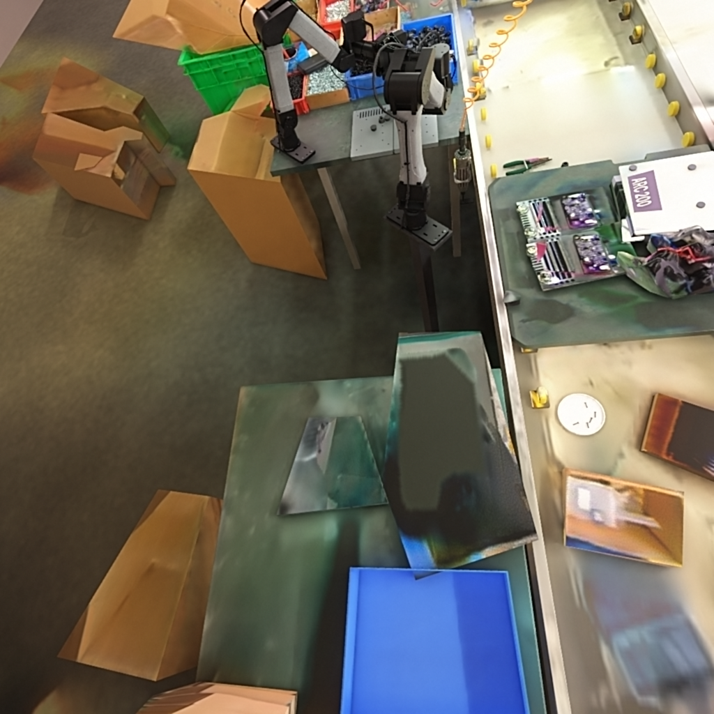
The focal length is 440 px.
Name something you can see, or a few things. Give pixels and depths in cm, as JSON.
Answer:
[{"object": "carton", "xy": [121, 171], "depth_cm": 258.3}, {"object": "flat trapezoidal panel", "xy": [341, 463], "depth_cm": 102.3}, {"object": "box", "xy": [617, 530], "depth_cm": 87.5}, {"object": "white round lid", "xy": [572, 410], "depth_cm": 103.3}]

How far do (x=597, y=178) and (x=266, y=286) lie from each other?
1603 mm

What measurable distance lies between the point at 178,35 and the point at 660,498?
2.589 metres

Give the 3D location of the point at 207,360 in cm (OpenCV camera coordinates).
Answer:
(-75.5, 1.6, 220.2)

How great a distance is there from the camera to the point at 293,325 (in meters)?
2.175

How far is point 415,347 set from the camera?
105.8 centimetres

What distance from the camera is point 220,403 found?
2072 mm

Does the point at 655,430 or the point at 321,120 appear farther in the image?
the point at 321,120

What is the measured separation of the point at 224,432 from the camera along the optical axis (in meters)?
1.998

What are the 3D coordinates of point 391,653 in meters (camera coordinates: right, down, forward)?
(0.067, 0.576, 0.847)

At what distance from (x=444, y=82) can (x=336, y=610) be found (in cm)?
132.6

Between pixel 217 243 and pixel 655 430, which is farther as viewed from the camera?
pixel 217 243

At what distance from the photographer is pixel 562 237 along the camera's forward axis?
1.153 metres

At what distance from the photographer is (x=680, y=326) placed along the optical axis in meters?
1.001

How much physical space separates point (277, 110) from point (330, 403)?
1.000m

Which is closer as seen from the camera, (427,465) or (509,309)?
(427,465)

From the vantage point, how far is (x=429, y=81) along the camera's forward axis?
990mm

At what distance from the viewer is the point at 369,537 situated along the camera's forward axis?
95.2 cm
